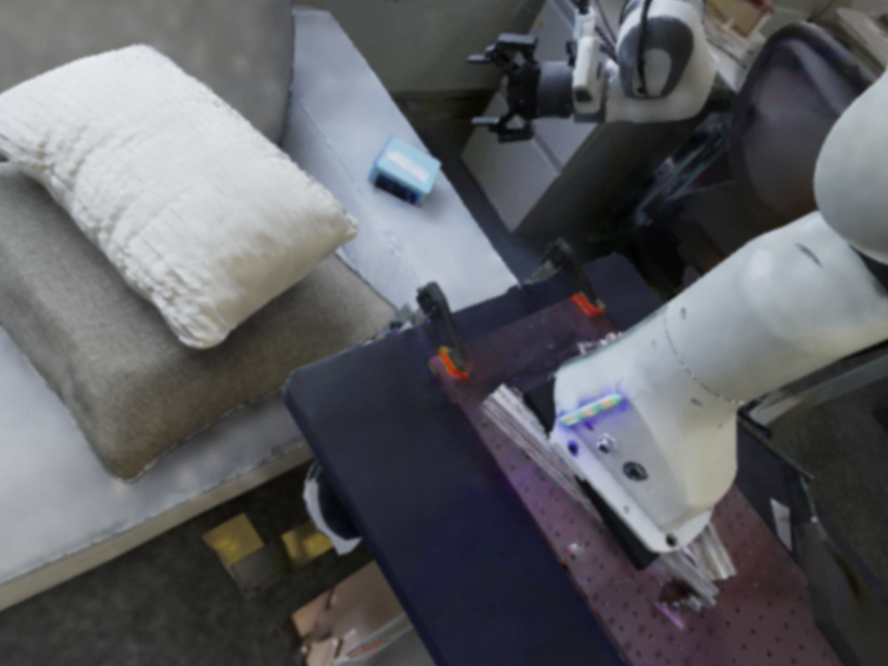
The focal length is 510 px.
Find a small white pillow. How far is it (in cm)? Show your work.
Position in the image: (76, 128)
Edges: (54, 68), (282, 292)
Size in the image = sqrt((282 - 54)^2 + (292 - 68)^2) = 320 px
True size ≈ 35.6 cm
Depth = focal length * true size / size in the image = 510 * 35.6 / 320 = 56.7 cm
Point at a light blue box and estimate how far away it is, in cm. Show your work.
Position in the image: (403, 161)
Edges: (378, 157), (432, 186)
Size in the image = sqrt((432 - 378)^2 + (186 - 157)^2) = 61 px
True size ≈ 12.0 cm
Depth = focal length * true size / size in the image = 510 * 12.0 / 61 = 100.3 cm
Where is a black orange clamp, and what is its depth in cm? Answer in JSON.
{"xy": [579, 276], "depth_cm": 67.7}
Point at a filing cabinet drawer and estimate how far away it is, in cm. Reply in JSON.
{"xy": [519, 178], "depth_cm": 179.5}
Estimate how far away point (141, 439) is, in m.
0.599
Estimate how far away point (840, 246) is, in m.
0.369
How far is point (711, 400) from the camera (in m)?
0.429
